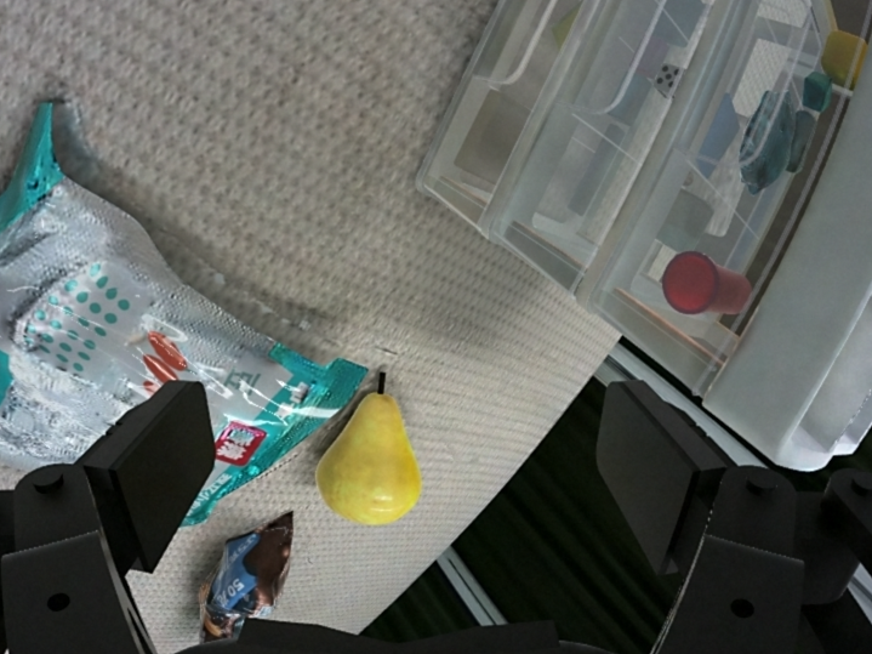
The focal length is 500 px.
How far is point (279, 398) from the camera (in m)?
0.25
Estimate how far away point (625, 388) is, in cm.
9.1
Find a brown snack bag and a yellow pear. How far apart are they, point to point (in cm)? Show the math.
Brown snack bag: at (248, 583), depth ≈ 30.3 cm
Yellow pear: at (362, 461), depth ≈ 30.2 cm
Difference across the image ≈ 13.1 cm
Depth difference = 30.3 - 30.2 = 0.1 cm
Total distance = √(difference across the image² + depth difference²) = √(13.1² + 0.1²) = 13.1 cm
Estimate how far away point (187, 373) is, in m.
0.21
